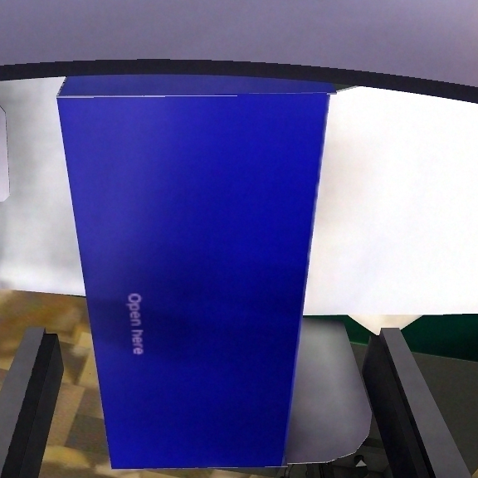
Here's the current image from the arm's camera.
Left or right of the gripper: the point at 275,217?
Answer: right
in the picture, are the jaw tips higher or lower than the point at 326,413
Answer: Higher
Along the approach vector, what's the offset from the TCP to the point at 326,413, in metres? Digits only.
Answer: 0.037
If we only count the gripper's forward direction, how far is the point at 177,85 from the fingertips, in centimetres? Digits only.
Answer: 2.1
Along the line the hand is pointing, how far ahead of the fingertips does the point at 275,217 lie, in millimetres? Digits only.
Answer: 16
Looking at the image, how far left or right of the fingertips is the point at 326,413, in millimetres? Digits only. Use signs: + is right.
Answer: 42
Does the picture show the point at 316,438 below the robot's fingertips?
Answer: Yes
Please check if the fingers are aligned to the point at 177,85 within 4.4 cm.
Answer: No
